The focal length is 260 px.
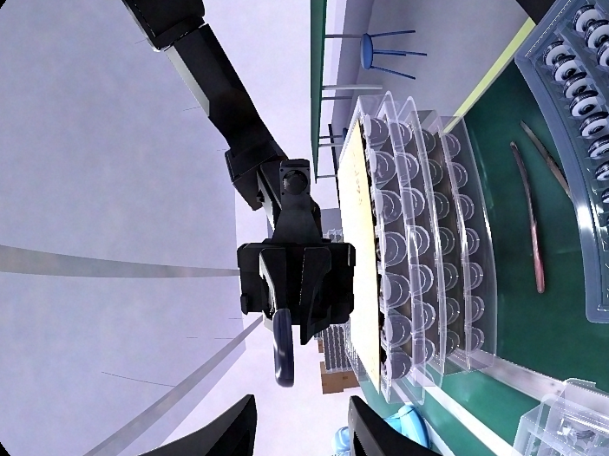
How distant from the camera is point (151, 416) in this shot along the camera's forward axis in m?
1.08

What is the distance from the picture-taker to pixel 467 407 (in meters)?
0.35

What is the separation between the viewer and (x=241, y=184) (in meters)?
0.43

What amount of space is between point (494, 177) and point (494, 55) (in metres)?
1.20

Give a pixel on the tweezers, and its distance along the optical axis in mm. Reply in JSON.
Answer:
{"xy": [559, 175], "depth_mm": 173}

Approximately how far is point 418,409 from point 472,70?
1.64m

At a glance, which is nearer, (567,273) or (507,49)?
(567,273)

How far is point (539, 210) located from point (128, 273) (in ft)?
5.43

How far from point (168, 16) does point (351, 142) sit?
1.180 feet

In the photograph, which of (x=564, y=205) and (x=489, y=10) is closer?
(x=564, y=205)

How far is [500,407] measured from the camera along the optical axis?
0.25m

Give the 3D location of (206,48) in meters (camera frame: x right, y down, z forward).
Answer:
(-0.157, -0.282, 0.324)

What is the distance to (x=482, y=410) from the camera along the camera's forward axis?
0.973 ft

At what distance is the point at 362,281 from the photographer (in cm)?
41.4

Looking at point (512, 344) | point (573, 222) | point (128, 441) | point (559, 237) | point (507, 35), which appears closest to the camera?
point (573, 222)

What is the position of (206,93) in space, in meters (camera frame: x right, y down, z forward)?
(-0.166, -0.224, 0.374)

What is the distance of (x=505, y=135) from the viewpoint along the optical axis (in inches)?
10.15

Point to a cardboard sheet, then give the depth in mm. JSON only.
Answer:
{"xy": [355, 205], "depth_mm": 426}

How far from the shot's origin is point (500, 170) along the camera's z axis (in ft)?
0.92
